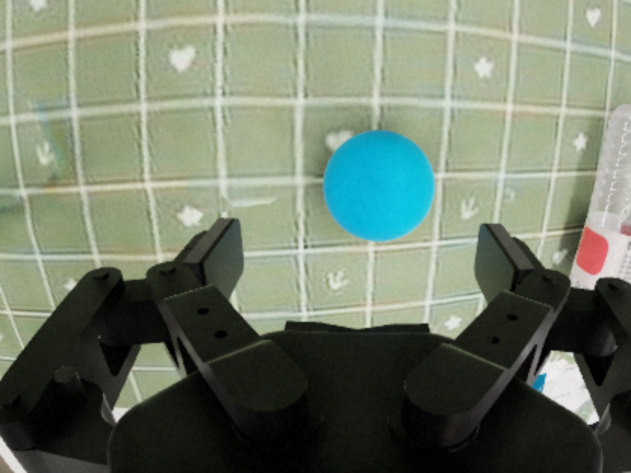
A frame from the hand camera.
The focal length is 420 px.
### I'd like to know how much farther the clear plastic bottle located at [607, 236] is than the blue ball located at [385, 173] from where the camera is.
The clear plastic bottle located at [607, 236] is 5.4 cm farther back.

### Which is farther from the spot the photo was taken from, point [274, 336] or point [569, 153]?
Farther: point [569, 153]

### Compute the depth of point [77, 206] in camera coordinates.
The depth is 25.0 cm.

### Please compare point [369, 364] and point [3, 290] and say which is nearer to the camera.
Point [369, 364], I think.

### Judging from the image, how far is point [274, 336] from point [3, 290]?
It comes to 30.6 cm.

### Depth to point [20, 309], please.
Depth: 27.8 cm.

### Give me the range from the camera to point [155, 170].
Looks like 24.6 cm.

